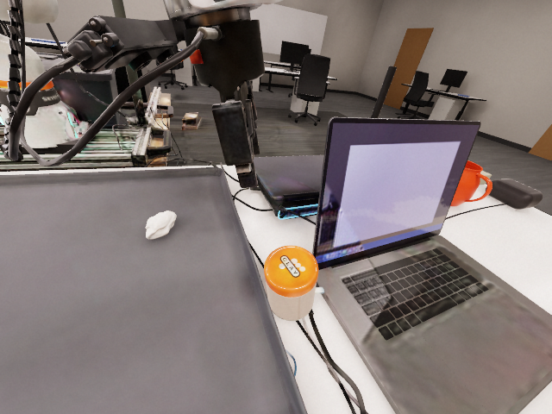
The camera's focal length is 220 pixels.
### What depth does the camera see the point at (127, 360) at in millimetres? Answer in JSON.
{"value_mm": 258}

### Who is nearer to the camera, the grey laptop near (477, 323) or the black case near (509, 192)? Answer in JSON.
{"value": "grey laptop"}

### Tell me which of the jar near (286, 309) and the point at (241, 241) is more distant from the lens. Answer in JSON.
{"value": "point at (241, 241)"}

